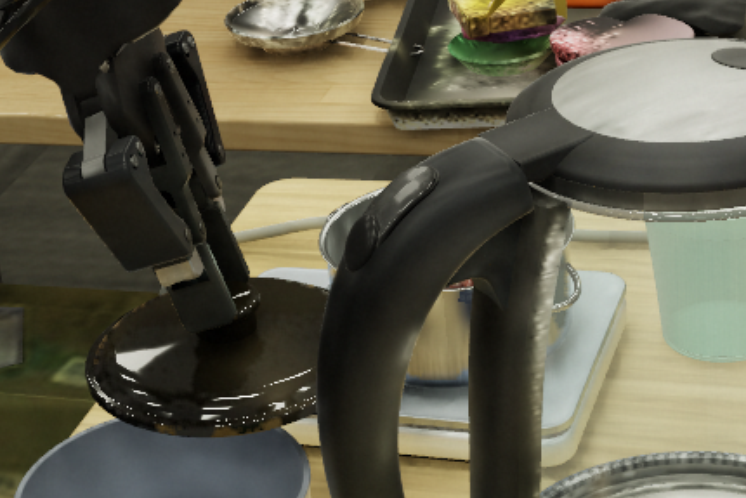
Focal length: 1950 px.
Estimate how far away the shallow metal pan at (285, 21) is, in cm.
167.8
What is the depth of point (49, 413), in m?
2.017
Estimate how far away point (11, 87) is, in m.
1.653
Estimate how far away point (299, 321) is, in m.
0.811
